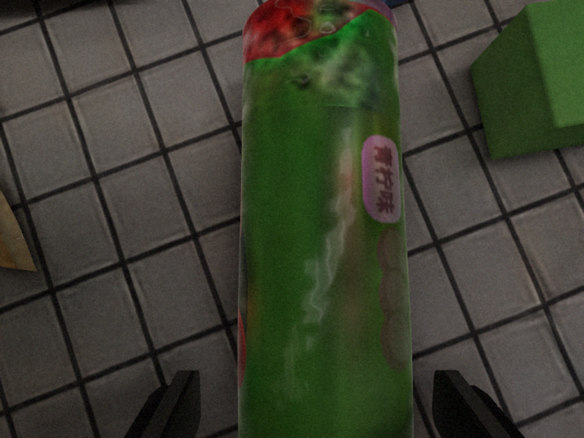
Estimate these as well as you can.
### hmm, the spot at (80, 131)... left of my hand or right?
left

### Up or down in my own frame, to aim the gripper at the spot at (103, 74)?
up

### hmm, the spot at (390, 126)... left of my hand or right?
right

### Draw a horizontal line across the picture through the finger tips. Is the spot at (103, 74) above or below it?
above

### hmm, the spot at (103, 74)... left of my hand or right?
left

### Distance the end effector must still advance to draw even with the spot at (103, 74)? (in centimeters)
7.7 cm

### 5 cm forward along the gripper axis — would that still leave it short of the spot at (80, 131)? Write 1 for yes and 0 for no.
1

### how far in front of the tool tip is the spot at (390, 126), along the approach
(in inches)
0.3 in

